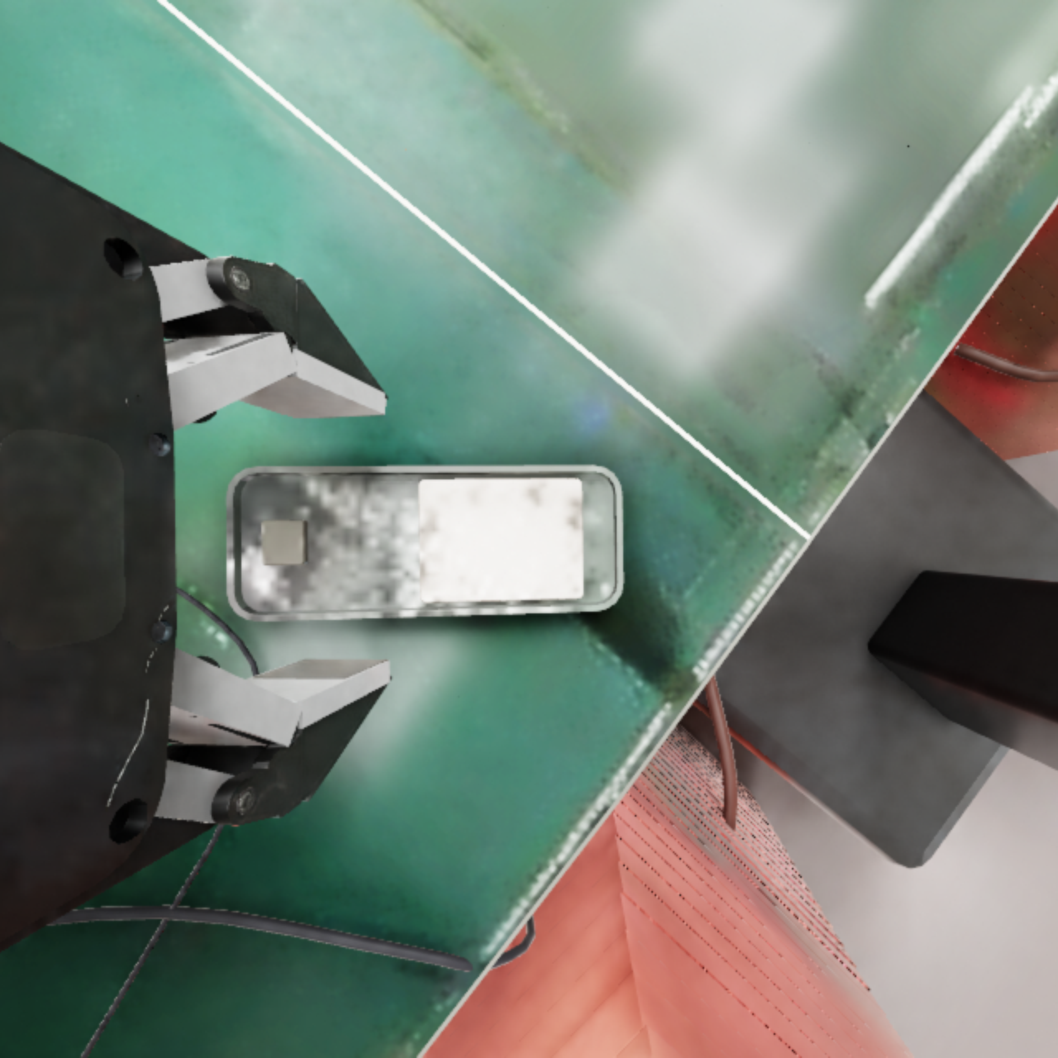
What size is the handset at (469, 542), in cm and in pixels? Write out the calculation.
True size ≈ 12.2 cm
Edges: (226, 544), (622, 542)
Size in the image = √((622 - 226)² + (544 - 542)²) = 396 px
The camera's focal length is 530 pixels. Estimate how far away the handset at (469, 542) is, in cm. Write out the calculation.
Depth = focal length × true size / size in the image = 530 × 12.2 / 396 = 16.3 cm
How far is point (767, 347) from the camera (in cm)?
19.1
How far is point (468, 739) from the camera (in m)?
0.178
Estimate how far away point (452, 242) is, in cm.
18.0
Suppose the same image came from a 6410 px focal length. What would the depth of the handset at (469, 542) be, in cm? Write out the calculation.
Depth = focal length × true size / size in the image = 6410 × 12.2 / 396 = 197.5 cm
